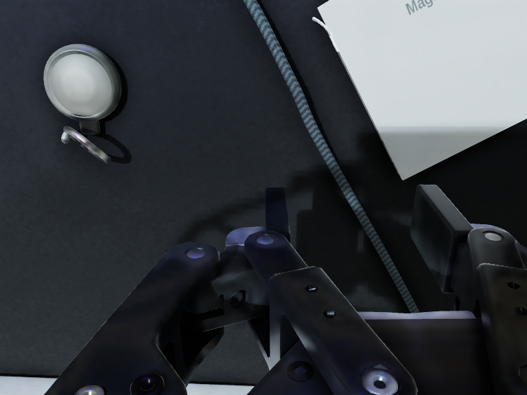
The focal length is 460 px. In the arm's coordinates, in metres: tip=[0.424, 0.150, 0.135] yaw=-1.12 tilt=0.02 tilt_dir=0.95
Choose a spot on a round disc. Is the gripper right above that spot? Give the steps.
Round disc: pixel (82, 72)
Going straight down, the gripper lands at: (331, 162)
Error right in the picture ~ -0.110 m
Error up in the picture ~ 0.042 m
Picture right, in the arm's axes = (cos(yaw), sin(yaw)) = (cos(-1.12), sin(-1.12)) = (0.436, -0.900)
Picture up, in the arm's axes = (-sin(yaw), cos(yaw)) = (0.900, 0.436)
Move = error right * picture right + error up * picture up = -0.110 * (0.436, -0.900) + 0.042 * (0.900, 0.436) = (-0.010, 0.117) m
New position = tip + move = (0.424, 0.150) + (-0.010, 0.117) = (0.414, 0.267) m
Length of the move = sqrt((-0.010)**2 + 0.117**2) = 0.117 m
Lined up (within 0.02 m)? 0.117 >= 0.02, so no
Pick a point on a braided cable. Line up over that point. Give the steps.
Braided cable: pixel (261, 20)
Going straight down, the gripper lands at: (331, 162)
Error right in the picture ~ -0.032 m
Error up in the picture ~ 0.062 m
Picture right, in the arm's axes = (cos(yaw), sin(yaw)) = (cos(-1.12), sin(-1.12)) = (0.436, -0.900)
Picture up, in the arm's axes = (-sin(yaw), cos(yaw)) = (0.900, 0.436)
Move = error right * picture right + error up * picture up = -0.032 * (0.436, -0.900) + 0.062 * (0.900, 0.436) = (0.042, 0.056) m
New position = tip + move = (0.424, 0.150) + (0.042, 0.056) = (0.466, 0.206) m
Length of the move = sqrt(0.042**2 + 0.056**2) = 0.070 m
Lined up before moving (within 0.02 m)? 0.070 >= 0.02, so no
